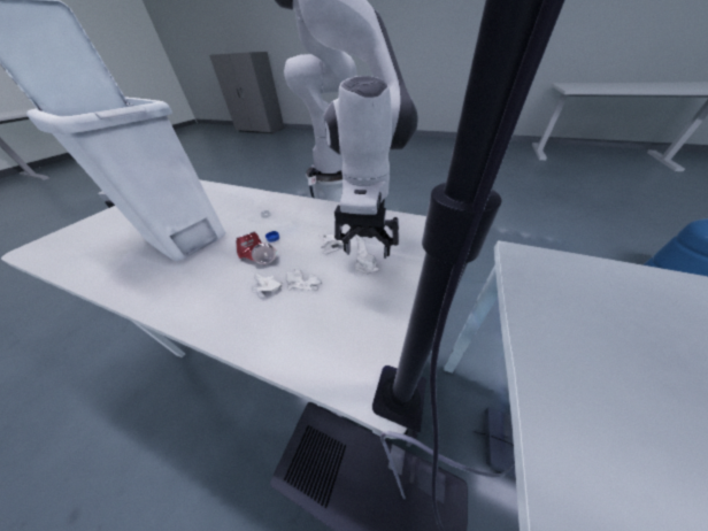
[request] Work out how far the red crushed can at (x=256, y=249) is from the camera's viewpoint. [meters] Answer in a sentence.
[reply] Its depth is about 0.573 m.
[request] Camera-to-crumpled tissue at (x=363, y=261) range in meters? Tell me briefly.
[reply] Maybe 0.563 m.
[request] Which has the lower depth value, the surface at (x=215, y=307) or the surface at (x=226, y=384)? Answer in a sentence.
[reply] The closer one is the surface at (x=215, y=307).
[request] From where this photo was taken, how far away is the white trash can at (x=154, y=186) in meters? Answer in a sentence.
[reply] The depth is 0.519 m.
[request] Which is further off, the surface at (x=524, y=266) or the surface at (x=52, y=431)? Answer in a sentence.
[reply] The surface at (x=52, y=431) lies farther out.
